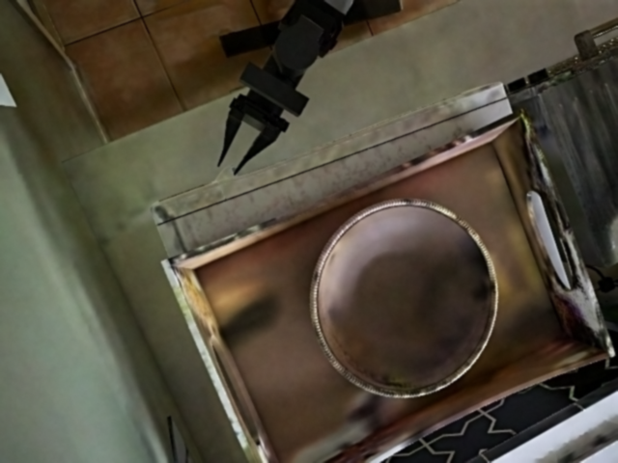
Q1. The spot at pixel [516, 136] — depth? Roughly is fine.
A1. 77 cm.

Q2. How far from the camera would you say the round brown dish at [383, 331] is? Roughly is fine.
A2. 78 cm.

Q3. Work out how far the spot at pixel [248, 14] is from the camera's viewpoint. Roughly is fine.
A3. 197 cm.

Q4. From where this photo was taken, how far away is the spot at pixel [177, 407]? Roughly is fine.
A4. 104 cm.

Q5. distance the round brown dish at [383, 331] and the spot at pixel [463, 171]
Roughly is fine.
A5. 25 cm.

